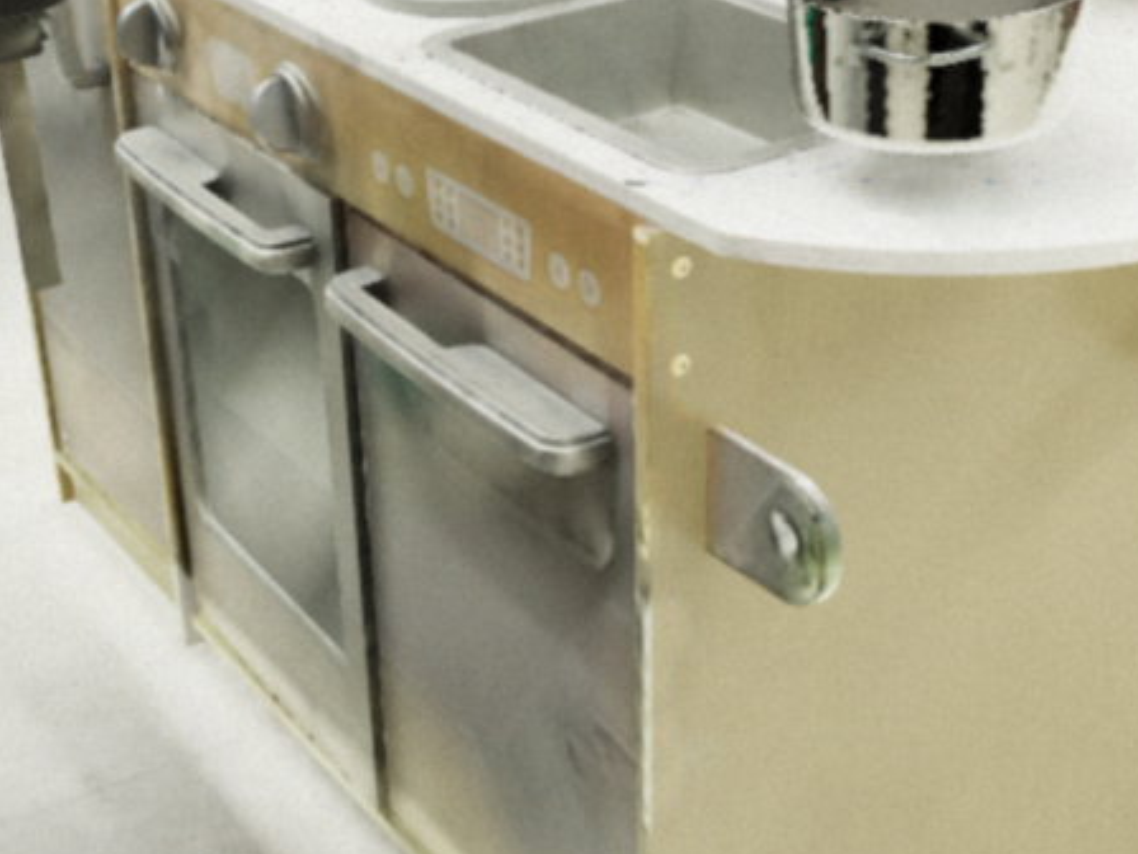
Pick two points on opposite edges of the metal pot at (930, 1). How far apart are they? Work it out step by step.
Real span ≈ 11.8 cm
Edge pixels: (787, 33), (1086, 33)
Apparent span = 1086 - 787 = 299 px
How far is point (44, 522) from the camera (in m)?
1.886
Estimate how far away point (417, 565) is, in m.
1.292
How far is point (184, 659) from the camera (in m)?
1.682
